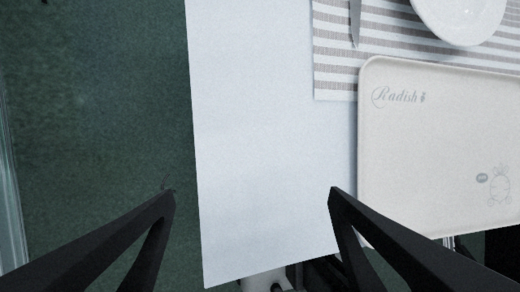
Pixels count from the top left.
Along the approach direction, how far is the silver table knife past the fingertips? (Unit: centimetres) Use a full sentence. For the fingertips to be even with the silver table knife, the arm must advance 23.8 centimeters.
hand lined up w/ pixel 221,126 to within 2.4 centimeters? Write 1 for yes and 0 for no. 0
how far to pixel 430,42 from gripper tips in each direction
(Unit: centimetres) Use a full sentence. Seen from the gripper's frame, the fingertips reach pixel 430,42 by moving 28.0 centimeters right, 6.4 centimeters up and 26.7 centimeters forward.
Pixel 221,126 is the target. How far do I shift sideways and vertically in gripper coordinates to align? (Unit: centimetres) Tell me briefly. Move 3.7 centimeters left and 1.4 centimeters down.
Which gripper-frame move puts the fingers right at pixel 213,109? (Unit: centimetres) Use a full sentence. The end effector reaches pixel 213,109 with its fingertips after moving 4.6 centimeters left, 0.3 centimeters up and 13.4 centimeters forward.
